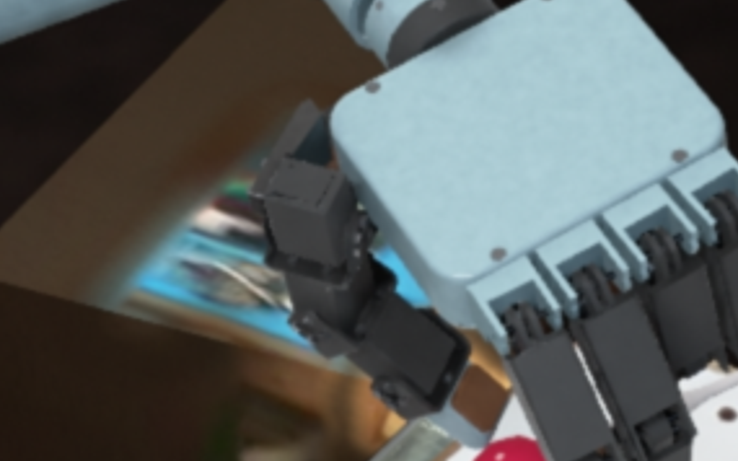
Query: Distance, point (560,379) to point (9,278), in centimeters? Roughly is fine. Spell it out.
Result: ninety-seven centimetres
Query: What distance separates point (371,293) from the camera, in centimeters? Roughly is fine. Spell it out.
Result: one hundred nine centimetres
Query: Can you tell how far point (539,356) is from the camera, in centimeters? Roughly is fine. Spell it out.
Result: one hundred one centimetres
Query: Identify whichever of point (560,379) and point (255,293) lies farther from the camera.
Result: point (255,293)
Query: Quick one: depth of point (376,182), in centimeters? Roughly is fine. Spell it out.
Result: one hundred four centimetres
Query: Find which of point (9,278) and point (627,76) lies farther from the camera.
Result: point (9,278)
